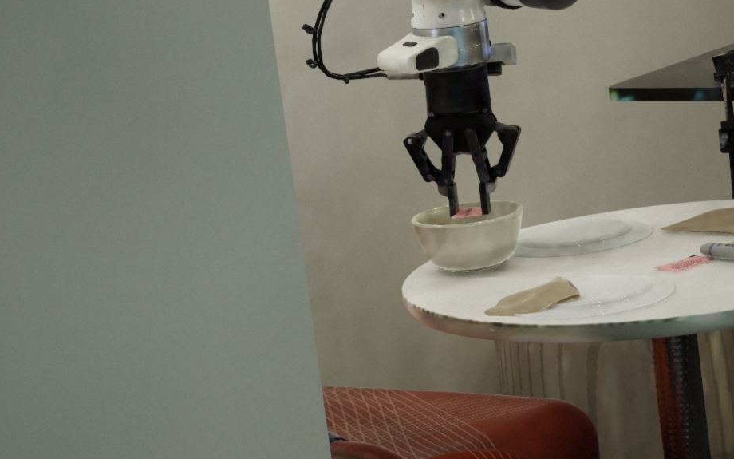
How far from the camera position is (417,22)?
3713mm

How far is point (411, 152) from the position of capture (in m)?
3.767

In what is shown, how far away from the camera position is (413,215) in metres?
4.975

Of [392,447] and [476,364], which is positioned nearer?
[392,447]

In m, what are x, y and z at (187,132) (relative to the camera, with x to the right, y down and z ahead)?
(-0.135, -0.073, 2.431)

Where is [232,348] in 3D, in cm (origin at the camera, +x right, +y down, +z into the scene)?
(-10.3, 9.1, 247.4)

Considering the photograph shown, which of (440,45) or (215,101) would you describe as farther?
(440,45)

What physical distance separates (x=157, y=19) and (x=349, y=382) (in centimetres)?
250.0

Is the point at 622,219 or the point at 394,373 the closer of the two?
the point at 622,219

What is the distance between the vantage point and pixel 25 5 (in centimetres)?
231.0

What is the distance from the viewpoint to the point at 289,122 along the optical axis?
475.5 centimetres

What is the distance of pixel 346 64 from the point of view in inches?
190.88

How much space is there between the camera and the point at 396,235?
494.7 centimetres

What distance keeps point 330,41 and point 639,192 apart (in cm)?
81.7

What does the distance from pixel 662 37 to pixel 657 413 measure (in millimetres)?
875

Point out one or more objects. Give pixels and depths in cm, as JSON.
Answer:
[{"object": "clear plate", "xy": [597, 290], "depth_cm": 352.7}, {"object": "brown flat sheet", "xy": [516, 304], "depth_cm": 353.3}, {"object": "bowl", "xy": [487, 246], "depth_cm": 372.7}]

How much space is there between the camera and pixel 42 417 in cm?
233.6

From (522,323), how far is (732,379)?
57.28 inches
